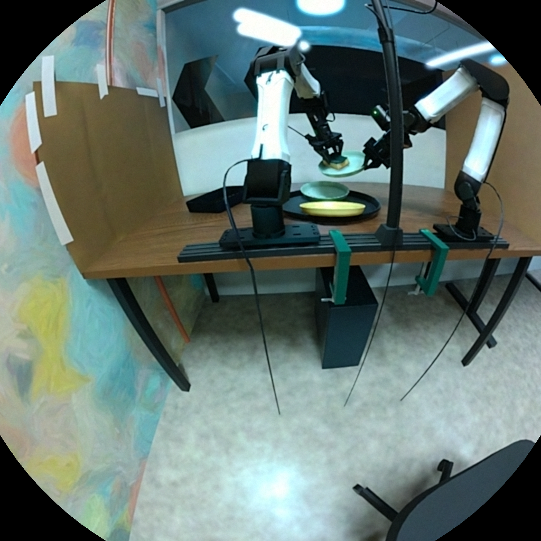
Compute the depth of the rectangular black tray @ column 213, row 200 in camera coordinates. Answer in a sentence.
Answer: The distance from the camera to the rectangular black tray @ column 213, row 200 is 0.900m.
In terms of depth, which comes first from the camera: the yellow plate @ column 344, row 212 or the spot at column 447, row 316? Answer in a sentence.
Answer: In this photo, of the yellow plate @ column 344, row 212 and the spot at column 447, row 316, the one closer to the camera is the yellow plate @ column 344, row 212.
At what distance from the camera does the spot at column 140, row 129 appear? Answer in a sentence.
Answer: From the look of it, the spot at column 140, row 129 is 0.693m from the camera.
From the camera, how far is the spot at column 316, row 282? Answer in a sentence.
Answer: The spot at column 316, row 282 is at a depth of 1.153m.
